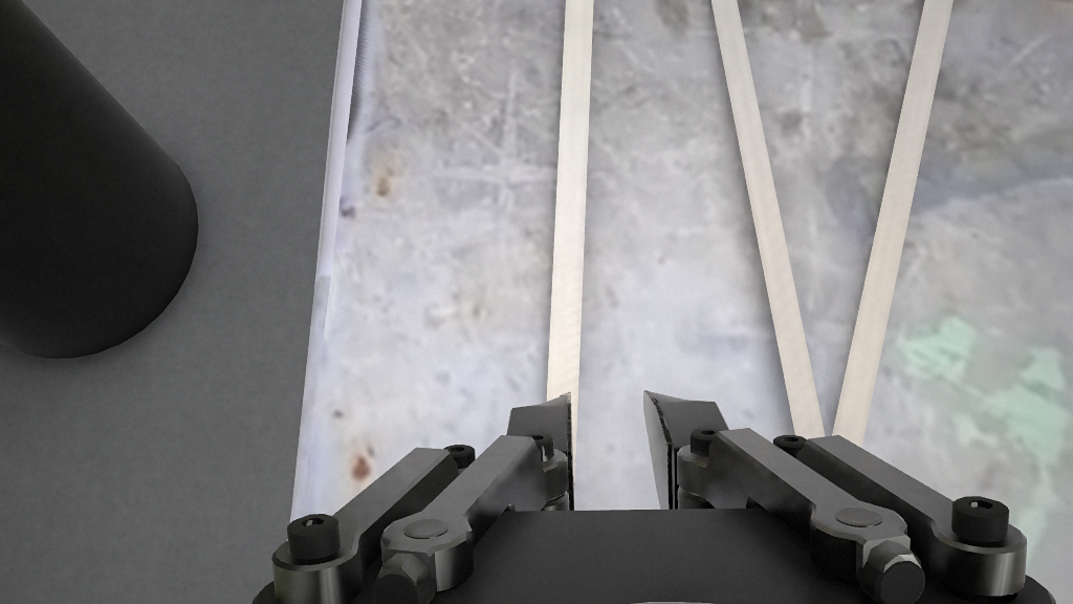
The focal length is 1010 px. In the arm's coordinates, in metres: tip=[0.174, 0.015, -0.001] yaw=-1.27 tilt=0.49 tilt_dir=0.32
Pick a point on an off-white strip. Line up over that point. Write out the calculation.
Off-white strip: pixel (746, 99)
Spot straight below the gripper: (606, 421)
Offset right in the picture ≈ 0.042 m
Offset up in the picture ≈ 0.088 m
Picture right, in the arm's axes = (cos(yaw), sin(yaw)) = (cos(-1.27), sin(-1.27)) = (0.296, -0.955)
Picture up, in the arm's axes = (-sin(yaw), cos(yaw)) = (0.955, 0.296)
Move = offset right × picture right + offset up × picture up = 0.042 × (0.296, -0.955) + 0.088 × (0.955, 0.296) = (0.096, -0.014) m
Target = tip + move = (0.174, 0.015) + (0.096, -0.014) = (0.270, 0.001) m
Distance to move = √(0.096² + (-0.014)²) = 0.097 m
Lined up already (within 0.02 m)? 0.097 ≥ 0.02, so no
